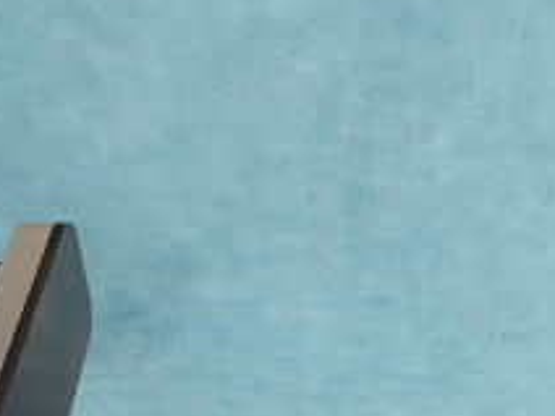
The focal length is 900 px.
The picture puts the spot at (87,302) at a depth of 134 millimetres.
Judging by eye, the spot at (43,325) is 113 millimetres from the camera.
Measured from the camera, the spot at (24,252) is 118 millimetres away.
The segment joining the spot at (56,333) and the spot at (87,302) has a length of 16 millimetres.
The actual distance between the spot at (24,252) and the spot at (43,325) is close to 11 millimetres.
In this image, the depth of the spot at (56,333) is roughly 118 millimetres.
